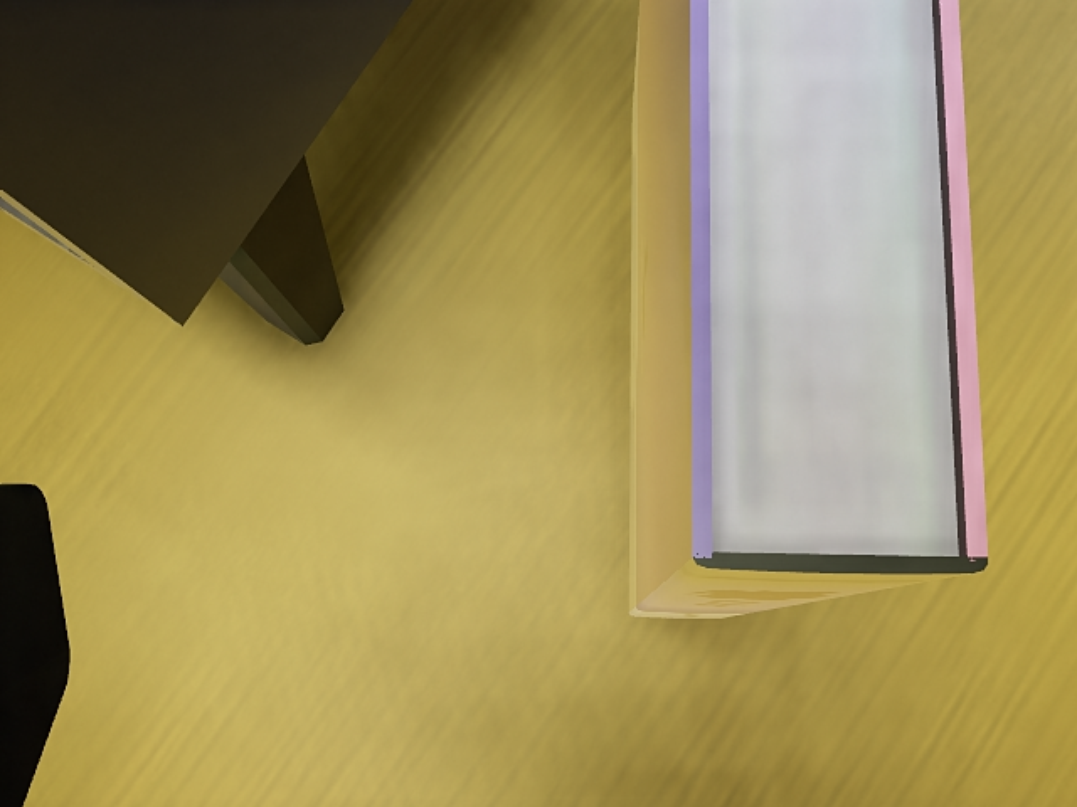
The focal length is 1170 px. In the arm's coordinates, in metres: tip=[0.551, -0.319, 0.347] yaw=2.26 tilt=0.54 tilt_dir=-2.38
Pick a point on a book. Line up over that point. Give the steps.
Book: pixel (810, 189)
Spot straight below the gripper: (602, 623)
Error right in the image: about 0.021 m
Error up in the image: about 0.043 m
Image right, in the arm's axes = (cos(yaw), sin(yaw)) = (cos(2.26), sin(2.26)) = (-0.636, 0.772)
Image up, in the arm's axes = (-sin(yaw), cos(yaw)) = (-0.772, -0.636)
Move = error right * image right + error up * image up = 0.021 * (-0.636, 0.772) + 0.043 * (-0.772, -0.636) = (-0.047, -0.011) m
Goal = tip + move = (0.551, -0.319) + (-0.047, -0.011) = (0.504, -0.330) m
Length of the move = sqrt((-0.047)^2 + (-0.011)^2) = 0.048 m
Lined up before the move (within 0.02 m)? 0.048 >= 0.02, so no
